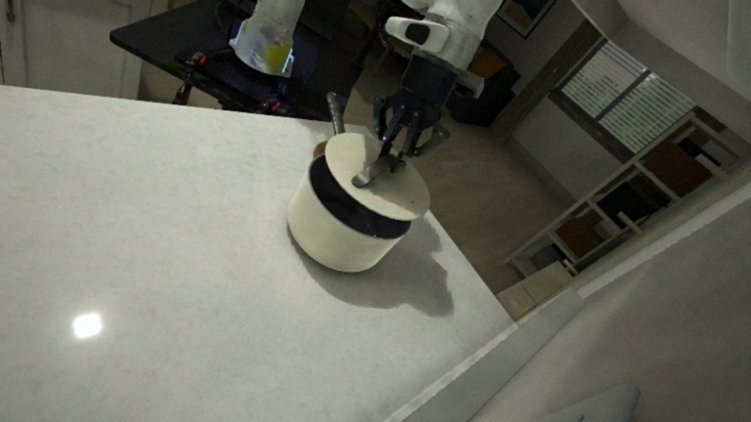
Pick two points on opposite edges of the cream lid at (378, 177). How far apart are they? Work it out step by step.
Real size ≈ 19.8 cm
Edge pixels: (329, 140), (425, 212)
Apparent size = √((425 - 329)² + (212 - 140)²) = 120 px
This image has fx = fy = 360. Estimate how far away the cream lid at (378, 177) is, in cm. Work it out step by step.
Depth = focal length × real size / apparent size = 360 × 19.8 / 120 = 59.4 cm
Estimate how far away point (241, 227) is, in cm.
56.4
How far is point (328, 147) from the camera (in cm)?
57.3
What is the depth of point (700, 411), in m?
0.13
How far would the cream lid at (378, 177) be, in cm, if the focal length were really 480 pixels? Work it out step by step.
Depth = focal length × real size / apparent size = 480 × 19.8 / 120 = 79.2 cm
